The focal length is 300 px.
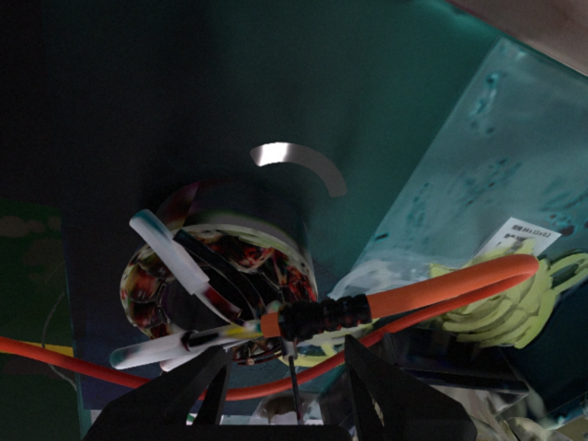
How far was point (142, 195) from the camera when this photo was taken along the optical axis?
0.21m

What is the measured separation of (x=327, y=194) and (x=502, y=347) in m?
0.29

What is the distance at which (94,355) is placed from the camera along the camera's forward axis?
320 mm

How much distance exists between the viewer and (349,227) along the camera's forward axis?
0.797ft

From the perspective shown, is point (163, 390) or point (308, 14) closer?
point (163, 390)

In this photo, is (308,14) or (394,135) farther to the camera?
(394,135)

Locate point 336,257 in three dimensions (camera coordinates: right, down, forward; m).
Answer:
(0.037, 0.032, 0.262)

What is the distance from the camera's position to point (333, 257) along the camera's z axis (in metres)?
0.26

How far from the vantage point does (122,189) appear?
210 millimetres

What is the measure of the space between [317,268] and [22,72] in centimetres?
74.9

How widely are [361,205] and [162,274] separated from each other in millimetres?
147

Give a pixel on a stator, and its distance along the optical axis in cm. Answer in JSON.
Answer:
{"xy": [182, 315], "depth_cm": 20.4}

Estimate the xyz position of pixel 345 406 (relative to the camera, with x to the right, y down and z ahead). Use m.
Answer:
(0.060, 0.216, 0.351)

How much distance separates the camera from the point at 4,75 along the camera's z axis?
612 millimetres

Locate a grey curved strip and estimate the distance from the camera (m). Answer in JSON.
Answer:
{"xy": [335, 183], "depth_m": 0.216}

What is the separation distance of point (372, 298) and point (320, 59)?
0.13 m

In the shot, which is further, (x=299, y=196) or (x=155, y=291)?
(x=299, y=196)

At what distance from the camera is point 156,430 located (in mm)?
79

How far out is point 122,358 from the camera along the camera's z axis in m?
0.16
